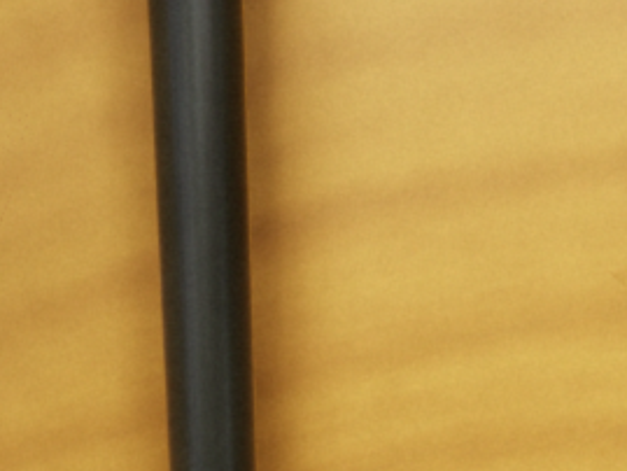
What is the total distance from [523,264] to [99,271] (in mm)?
21

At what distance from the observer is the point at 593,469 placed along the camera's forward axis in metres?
0.092

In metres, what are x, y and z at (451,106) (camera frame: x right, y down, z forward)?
(0.006, -0.006, 0.079)

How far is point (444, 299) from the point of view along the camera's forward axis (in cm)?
8.6

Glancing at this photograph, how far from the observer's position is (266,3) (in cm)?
7.6

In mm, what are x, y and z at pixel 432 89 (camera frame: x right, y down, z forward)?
(5, -7, 79)

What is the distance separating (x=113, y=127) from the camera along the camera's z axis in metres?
0.080

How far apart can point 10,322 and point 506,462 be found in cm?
2.8

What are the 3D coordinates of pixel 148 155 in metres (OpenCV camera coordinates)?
(-0.008, -0.004, 0.081)

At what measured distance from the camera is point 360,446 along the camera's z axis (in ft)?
0.299

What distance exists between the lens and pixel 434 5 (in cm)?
7.6

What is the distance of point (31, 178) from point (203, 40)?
0.015m

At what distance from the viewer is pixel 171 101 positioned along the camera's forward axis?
0.073 metres

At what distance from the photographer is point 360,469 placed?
0.092 m

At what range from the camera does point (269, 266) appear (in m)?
0.084
